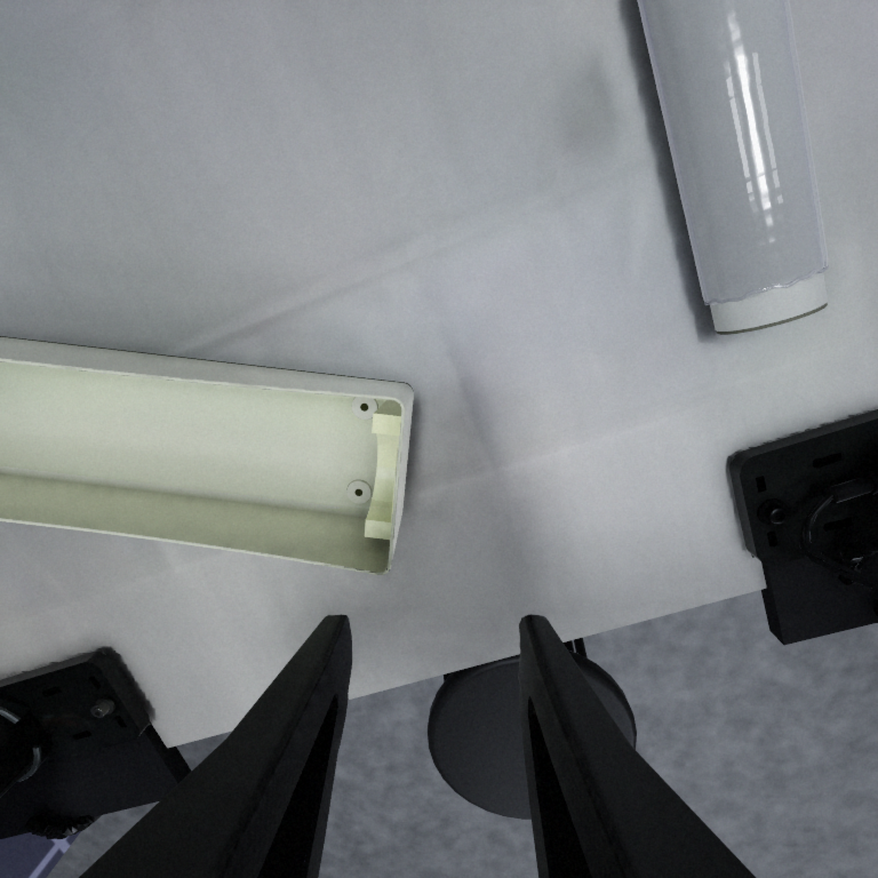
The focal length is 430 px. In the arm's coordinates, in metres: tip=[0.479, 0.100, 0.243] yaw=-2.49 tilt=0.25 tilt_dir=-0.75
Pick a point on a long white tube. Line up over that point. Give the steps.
Long white tube: pixel (744, 128)
Going straight down, the gripper lands at: (453, 440)
Offset right in the picture: about 0.114 m
Offset up in the picture: about 0.143 m
Picture right, in the arm's axes = (cos(yaw), sin(yaw)) = (cos(-2.49), sin(-2.49)) = (-0.795, -0.606)
Picture up, in the arm's axes = (-sin(yaw), cos(yaw)) = (0.606, -0.795)
Move = offset right * picture right + offset up * picture up = 0.114 * (-0.795, -0.606) + 0.143 * (0.606, -0.795) = (-0.004, -0.183) m
Target = tip + move = (0.479, 0.100) + (-0.004, -0.183) = (0.475, -0.083) m
Length of the move = sqrt((-0.004)^2 + (-0.183)^2) = 0.183 m
Already lined up (within 0.02 m)? 0.183 >= 0.02, so no
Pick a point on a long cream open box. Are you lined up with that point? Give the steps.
Long cream open box: pixel (81, 468)
Going straight down, the gripper lands at: (453, 440)
Offset right in the picture: about -0.228 m
Offset up in the picture: about -0.021 m
Picture right, in the arm's axes = (cos(yaw), sin(yaw)) = (cos(-2.49), sin(-2.49)) = (-0.795, -0.606)
Picture up, in the arm's axes = (-sin(yaw), cos(yaw)) = (0.606, -0.795)
Move = offset right * picture right + offset up * picture up = -0.228 * (-0.795, -0.606) + (-0.021) * (0.606, -0.795) = (0.169, 0.155) m
Target = tip + move = (0.479, 0.100) + (0.169, 0.155) = (0.648, 0.255) m
Length of the move = sqrt(0.169^2 + 0.155^2) = 0.229 m
Lined up (within 0.02 m)? 0.229 >= 0.02, so no
